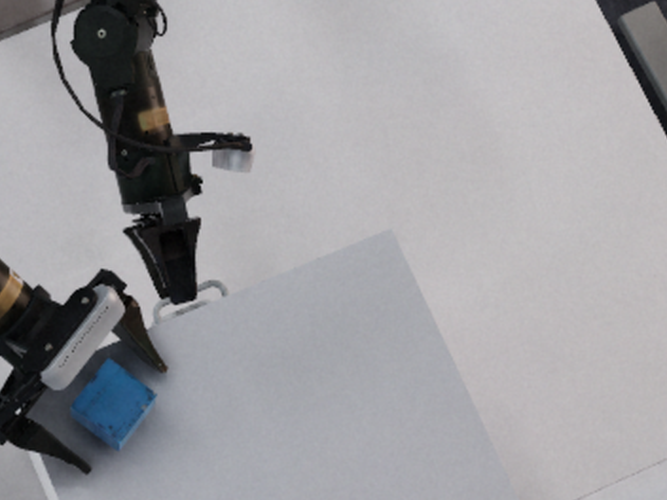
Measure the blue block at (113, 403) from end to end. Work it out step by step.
Physical span ≈ 5.6 cm
Opposite edges: (93, 431), (134, 376)
Apparent span = √((134 - 93)² + (431 - 376)²) = 69 px
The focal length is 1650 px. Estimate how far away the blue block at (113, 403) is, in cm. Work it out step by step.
Depth = focal length × physical span / apparent span = 1650 × 5.6 / 69 = 133.9 cm
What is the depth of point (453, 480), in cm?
136.7
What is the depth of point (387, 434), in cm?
137.2
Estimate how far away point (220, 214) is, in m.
1.761
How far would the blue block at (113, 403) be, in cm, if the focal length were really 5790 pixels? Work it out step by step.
Depth = focal length × physical span / apparent span = 5790 × 5.6 / 69 = 469.9 cm
